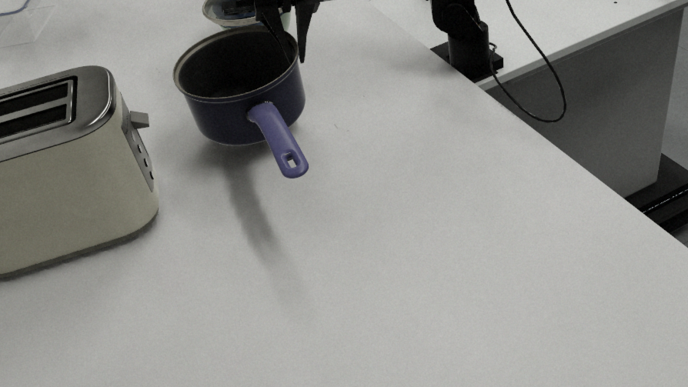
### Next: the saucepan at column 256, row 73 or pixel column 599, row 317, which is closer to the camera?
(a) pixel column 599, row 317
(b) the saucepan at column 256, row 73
a

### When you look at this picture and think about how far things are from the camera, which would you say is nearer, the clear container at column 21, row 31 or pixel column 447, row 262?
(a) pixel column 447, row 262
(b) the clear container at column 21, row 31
a

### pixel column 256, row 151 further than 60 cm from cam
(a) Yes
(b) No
a

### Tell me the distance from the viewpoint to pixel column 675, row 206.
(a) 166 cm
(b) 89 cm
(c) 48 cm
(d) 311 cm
a

